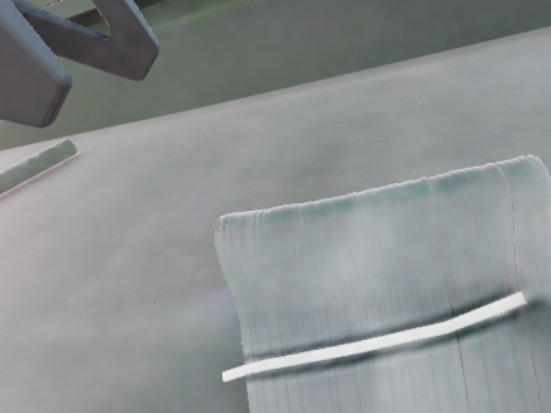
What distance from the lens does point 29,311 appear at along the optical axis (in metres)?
0.250

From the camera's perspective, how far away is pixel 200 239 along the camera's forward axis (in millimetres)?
259

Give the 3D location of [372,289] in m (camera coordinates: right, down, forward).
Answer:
(0.027, 0.023, 0.115)

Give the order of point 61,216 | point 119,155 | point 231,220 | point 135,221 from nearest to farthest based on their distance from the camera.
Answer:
point 231,220, point 135,221, point 61,216, point 119,155

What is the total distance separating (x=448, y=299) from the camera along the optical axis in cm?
10.7

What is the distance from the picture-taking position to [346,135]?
0.333 meters

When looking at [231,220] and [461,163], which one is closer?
[231,220]

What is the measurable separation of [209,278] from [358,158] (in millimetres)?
134

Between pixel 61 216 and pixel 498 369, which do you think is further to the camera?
pixel 61 216

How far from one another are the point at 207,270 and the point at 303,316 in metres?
0.112

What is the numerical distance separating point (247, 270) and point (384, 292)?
0.040 metres

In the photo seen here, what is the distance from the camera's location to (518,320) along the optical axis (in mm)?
99

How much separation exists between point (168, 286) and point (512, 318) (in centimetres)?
17.0

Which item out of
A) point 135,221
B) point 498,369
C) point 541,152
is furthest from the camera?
point 135,221

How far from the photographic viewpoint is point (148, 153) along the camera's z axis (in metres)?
0.468

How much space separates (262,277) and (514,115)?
23.5cm

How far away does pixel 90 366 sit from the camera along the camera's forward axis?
0.627ft

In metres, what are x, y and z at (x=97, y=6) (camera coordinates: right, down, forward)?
(-0.054, -0.062, 0.133)

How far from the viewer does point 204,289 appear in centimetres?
21.2

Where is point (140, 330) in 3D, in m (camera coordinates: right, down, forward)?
(-0.061, 0.057, 0.201)

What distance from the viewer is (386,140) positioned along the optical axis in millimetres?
300

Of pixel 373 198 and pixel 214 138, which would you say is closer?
pixel 373 198

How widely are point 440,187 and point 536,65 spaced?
316 mm
